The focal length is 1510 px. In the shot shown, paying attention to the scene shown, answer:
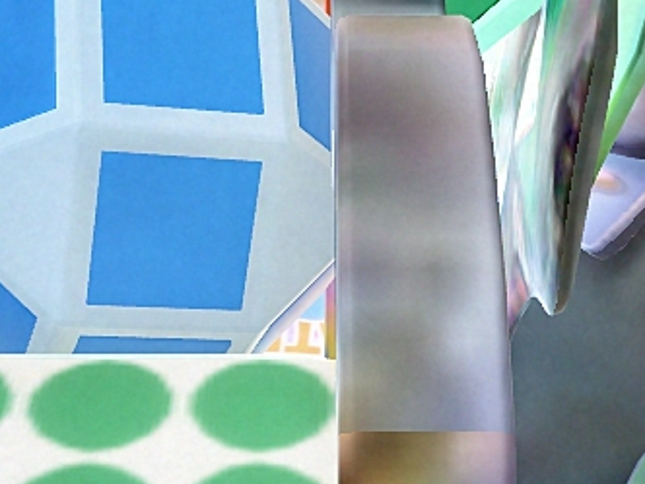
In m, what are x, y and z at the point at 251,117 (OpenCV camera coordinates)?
(-0.006, -0.010, 0.122)

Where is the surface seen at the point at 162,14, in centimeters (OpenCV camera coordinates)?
(-1.3, -1.8, 12.3)

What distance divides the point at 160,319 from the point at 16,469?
0.125ft

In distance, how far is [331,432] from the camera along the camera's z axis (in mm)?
91

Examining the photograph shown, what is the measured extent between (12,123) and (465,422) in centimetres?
8.5

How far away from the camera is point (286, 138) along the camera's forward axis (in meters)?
0.123

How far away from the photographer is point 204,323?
0.126m

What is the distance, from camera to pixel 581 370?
1.413 ft

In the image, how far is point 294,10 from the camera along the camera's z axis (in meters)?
0.130

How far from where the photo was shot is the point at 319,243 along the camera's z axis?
130 millimetres

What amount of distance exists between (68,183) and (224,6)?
0.020m

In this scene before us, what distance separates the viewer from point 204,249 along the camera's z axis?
0.123m

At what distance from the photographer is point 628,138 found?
481mm

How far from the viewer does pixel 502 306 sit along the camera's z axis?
4.4 cm

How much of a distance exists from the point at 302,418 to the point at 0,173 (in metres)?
0.041

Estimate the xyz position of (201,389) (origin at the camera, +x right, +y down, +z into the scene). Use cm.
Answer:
(-0.8, 0.9, 9.4)

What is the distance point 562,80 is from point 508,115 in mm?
52
